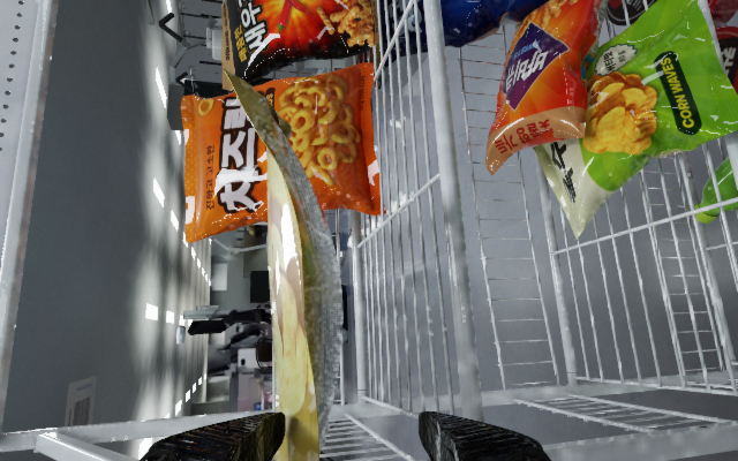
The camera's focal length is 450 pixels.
### how far away is the green corn snack bag located at (633,89) from point (633,212)
(in mm)
931

### Tell which is farther away: point (276,273) or the green corn snack bag located at (633,89).
green corn snack bag located at (633,89)

### Tell me the distance between the camera and point (679,123). (in mm)
382

